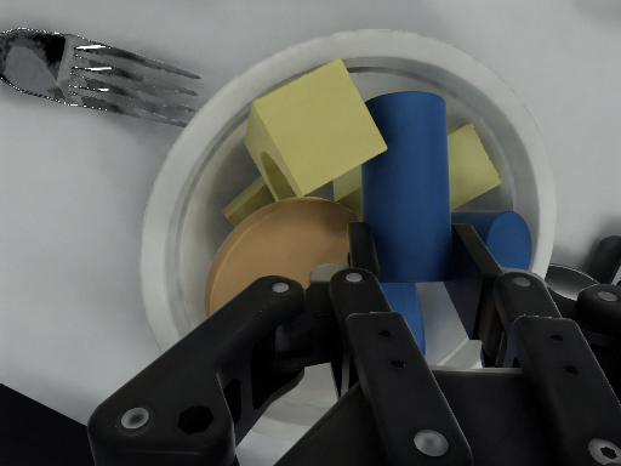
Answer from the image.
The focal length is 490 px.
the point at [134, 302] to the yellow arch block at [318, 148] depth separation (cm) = 7.9
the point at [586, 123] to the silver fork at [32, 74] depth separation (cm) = 7.5
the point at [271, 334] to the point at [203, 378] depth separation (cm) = 2.9
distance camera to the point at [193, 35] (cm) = 19.1
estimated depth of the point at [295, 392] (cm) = 20.0
